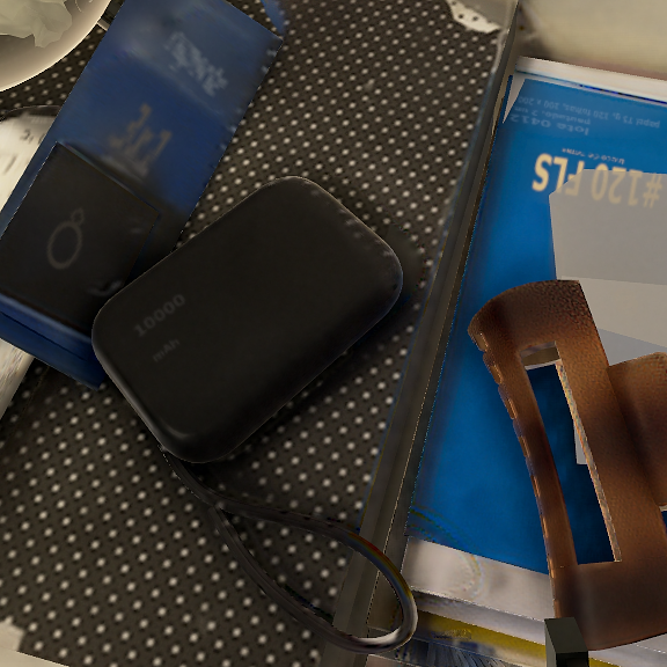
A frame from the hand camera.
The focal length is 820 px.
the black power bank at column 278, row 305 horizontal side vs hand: left
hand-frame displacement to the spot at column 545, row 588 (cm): left 1.0, down 1.2 and forward 6.4
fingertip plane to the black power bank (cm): 5.3
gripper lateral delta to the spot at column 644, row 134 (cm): right 3.5
